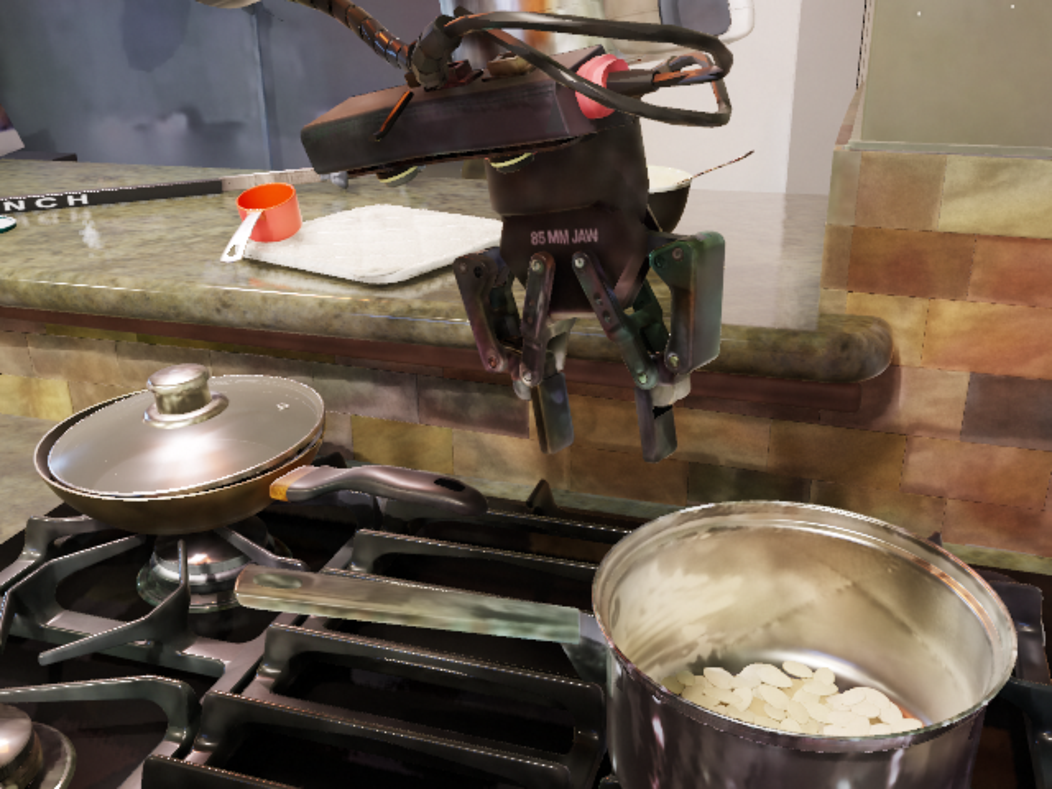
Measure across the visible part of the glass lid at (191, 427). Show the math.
Actual span ≈ 19.2 cm
Edge pixels: (51, 451), (325, 406)
Span in pixels = √((325 - 51)² + (451 - 406)²) = 278 px
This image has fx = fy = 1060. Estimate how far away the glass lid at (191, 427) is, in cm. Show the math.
Depth = focal length × actual span / span in pixels = 1060 × 19.2 / 278 = 73.2 cm
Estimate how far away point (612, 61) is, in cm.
36.3
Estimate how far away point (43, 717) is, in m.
0.63
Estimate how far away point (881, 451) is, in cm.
79.2
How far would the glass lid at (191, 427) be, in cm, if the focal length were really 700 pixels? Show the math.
Depth = focal length × actual span / span in pixels = 700 × 19.2 / 278 = 48.3 cm
